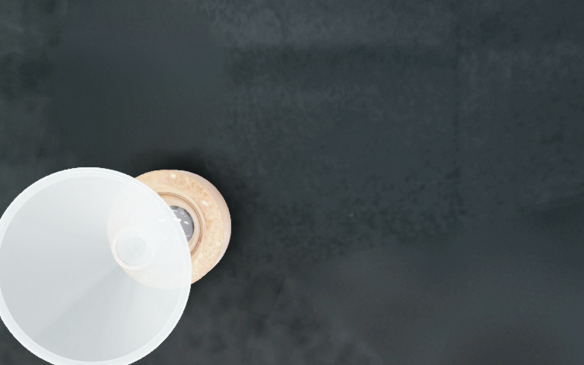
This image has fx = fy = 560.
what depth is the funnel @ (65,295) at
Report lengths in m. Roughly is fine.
0.28 metres
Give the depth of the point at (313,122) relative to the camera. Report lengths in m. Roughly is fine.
0.39 metres
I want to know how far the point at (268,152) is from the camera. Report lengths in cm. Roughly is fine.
40 centimetres
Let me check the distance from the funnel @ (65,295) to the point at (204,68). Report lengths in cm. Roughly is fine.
19 centimetres
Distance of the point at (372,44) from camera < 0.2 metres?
no
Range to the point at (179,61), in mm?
398 millimetres
